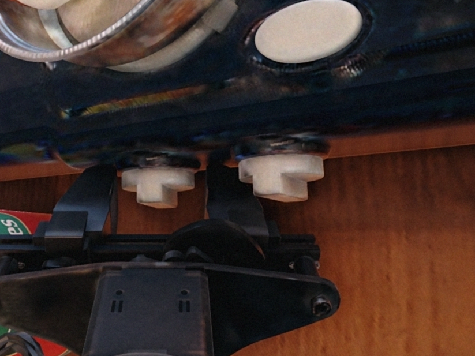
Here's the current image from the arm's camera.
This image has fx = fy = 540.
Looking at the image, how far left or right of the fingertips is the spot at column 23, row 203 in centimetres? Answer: Probably 7 cm to the left.
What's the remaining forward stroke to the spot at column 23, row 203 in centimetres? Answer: 6 cm or so.
